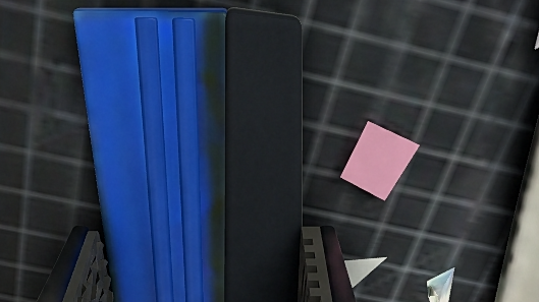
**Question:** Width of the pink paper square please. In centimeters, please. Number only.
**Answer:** 1.2

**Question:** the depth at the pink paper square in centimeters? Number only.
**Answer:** 11.3

